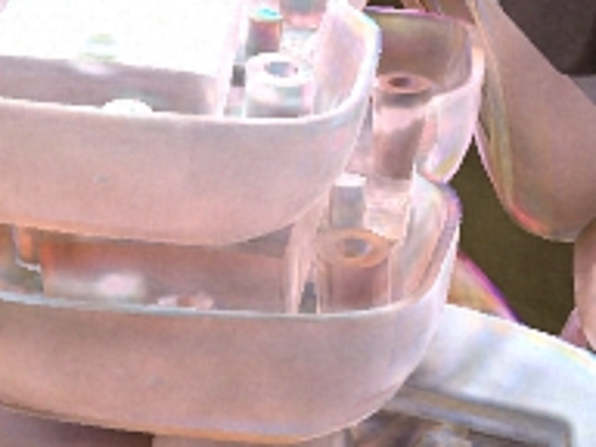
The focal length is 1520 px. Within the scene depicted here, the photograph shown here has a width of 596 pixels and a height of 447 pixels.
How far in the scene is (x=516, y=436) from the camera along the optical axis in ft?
0.550

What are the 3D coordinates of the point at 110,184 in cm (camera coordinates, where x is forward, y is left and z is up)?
(14.7, 1.8, 0.4)

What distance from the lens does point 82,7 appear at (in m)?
0.174

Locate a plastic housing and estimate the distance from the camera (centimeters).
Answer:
(110, 103), 15.5 centimeters

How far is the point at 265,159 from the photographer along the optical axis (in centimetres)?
14.5

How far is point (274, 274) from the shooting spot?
0.154 metres

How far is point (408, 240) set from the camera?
0.545 ft

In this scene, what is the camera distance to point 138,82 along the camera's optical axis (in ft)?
0.527

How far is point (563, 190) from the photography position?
0.207 meters

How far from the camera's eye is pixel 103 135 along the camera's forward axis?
0.470ft

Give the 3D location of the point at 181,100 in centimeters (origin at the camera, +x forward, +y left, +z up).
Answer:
(16.1, 1.2, 1.3)

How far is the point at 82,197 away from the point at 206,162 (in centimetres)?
1.3
